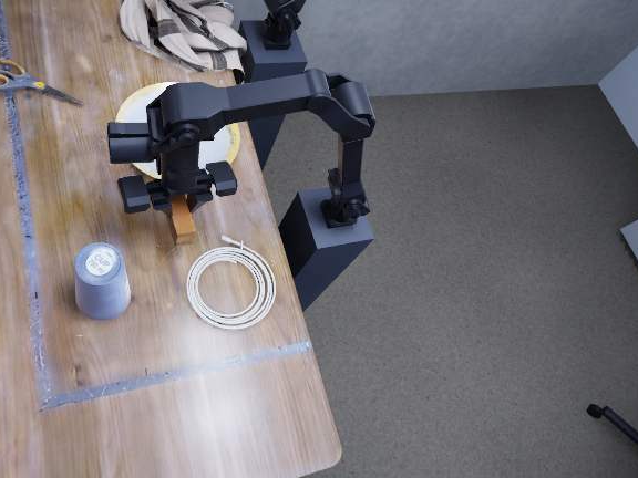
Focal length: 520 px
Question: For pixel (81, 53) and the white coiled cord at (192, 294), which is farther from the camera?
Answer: Pixel (81, 53).

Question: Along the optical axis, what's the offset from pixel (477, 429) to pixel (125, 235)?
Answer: -1016 mm.

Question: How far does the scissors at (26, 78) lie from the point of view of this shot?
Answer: 1029 mm.

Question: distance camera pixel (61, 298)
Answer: 886 mm.

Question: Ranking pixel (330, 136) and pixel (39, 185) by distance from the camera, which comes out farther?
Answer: Pixel (330, 136).

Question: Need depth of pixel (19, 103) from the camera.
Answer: 1015 mm.

